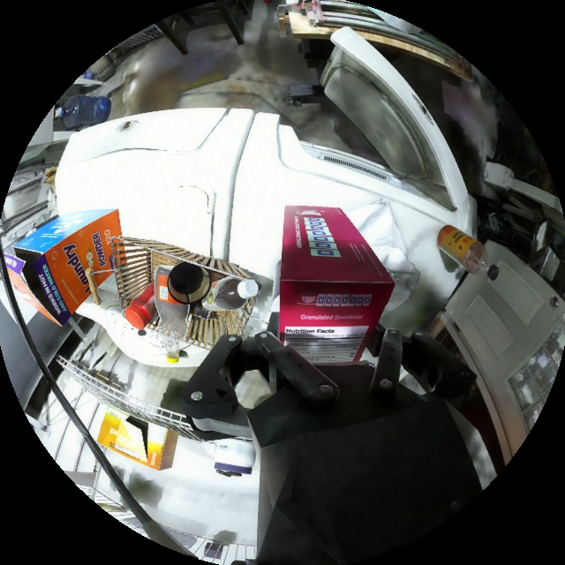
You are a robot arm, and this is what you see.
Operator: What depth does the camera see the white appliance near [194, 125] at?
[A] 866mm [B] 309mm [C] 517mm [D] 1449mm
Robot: [B] 309mm
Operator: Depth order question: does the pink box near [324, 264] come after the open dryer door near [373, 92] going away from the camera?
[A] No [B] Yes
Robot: [A] No
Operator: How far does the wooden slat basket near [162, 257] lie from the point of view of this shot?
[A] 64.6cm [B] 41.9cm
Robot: [B] 41.9cm
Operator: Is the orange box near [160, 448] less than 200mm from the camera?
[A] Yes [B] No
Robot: [B] No
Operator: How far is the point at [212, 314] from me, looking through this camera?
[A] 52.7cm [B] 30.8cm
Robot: [A] 52.7cm
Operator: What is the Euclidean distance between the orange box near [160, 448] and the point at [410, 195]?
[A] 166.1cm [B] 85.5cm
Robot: [B] 85.5cm
